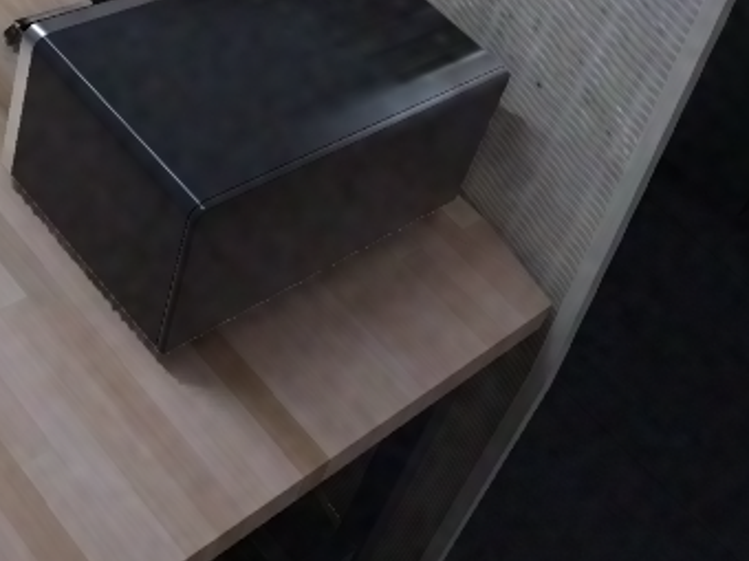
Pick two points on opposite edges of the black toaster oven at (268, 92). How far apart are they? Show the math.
True size: about 45.7 cm
Edge pixels: (42, 213), (433, 4)
Size in the image = sqrt((433 - 42)^2 + (213 - 4)^2) = 443 px
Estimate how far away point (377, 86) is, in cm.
117.9
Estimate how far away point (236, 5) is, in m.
1.209
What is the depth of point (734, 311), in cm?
258.1
